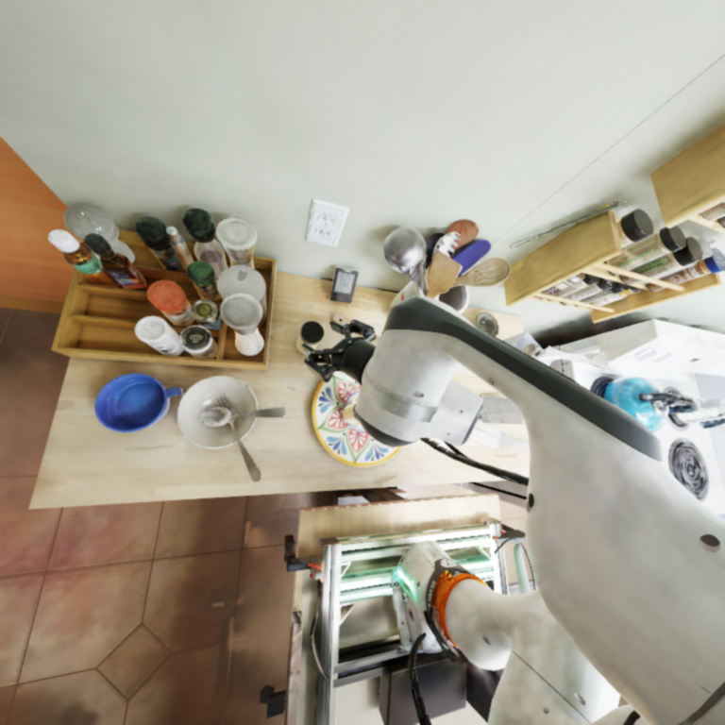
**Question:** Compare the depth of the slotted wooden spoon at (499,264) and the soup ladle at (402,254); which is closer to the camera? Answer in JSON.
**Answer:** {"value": "soup ladle"}

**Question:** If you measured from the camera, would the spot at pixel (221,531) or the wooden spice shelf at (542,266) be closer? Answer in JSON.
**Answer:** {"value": "wooden spice shelf at (542,266)"}

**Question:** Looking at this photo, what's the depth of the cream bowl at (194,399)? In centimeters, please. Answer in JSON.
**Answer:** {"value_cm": 54.4}

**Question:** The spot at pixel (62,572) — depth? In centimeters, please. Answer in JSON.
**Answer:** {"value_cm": 108.6}

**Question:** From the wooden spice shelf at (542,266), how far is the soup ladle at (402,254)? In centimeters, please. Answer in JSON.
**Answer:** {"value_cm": 32.4}

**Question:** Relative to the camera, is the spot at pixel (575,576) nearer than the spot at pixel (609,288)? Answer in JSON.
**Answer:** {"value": true}

